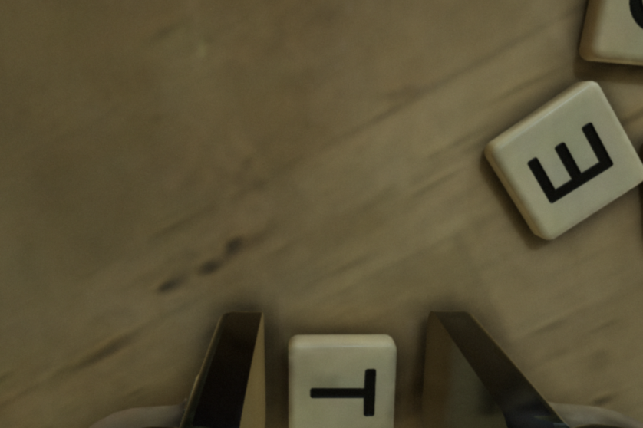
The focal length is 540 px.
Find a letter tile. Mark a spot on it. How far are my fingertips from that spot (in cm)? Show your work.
Where the fingertips would meet: at (342, 365), depth ≈ 9.5 cm
Letter tile: at (349, 377), depth ≈ 9.4 cm
Forward = object depth − fingertip depth = 9.4 − 9.5 = -0.1 cm
Right of the fingertips ≈ 0.1 cm
Down from the fingertips ≈ 0.2 cm
Straight-line distance = √(forward² + right² + down²) = √((-0.1)² + 0.1² + 0.2²) = 0.2 cm
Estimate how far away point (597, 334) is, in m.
0.097
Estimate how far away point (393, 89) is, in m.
0.087
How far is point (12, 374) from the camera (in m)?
0.099
